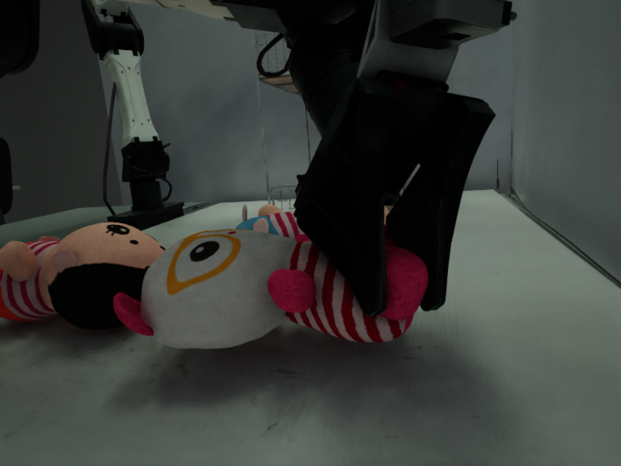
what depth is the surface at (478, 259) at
50.7 centimetres.
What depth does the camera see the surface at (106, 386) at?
29.2 centimetres.
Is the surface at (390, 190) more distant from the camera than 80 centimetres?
No.
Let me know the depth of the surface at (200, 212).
107.5 centimetres.
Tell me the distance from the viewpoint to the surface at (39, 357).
34.3 centimetres.
